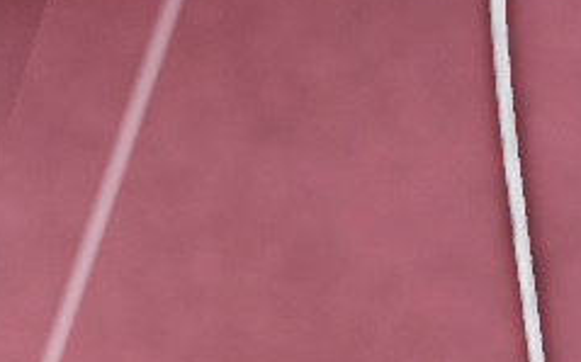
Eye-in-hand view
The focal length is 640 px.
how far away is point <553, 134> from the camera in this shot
301 mm.

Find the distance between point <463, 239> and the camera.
309 mm.

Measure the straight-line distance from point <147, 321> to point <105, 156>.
86 mm.

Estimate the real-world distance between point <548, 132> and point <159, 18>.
197 mm.

